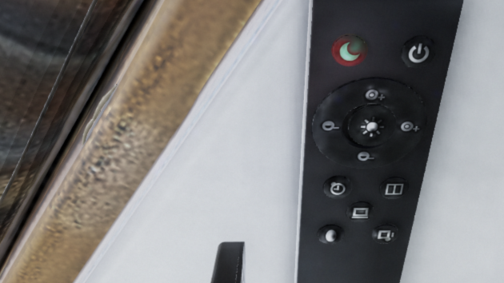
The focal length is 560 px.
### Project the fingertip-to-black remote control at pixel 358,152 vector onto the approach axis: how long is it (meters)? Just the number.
0.010

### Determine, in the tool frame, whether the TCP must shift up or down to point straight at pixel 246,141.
up

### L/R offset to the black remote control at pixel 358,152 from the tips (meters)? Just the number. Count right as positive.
-0.005

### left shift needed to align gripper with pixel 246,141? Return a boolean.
True

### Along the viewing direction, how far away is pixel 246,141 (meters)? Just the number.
0.189

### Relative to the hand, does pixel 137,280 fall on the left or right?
left

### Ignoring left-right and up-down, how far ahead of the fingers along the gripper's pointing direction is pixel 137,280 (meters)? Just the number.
0.052

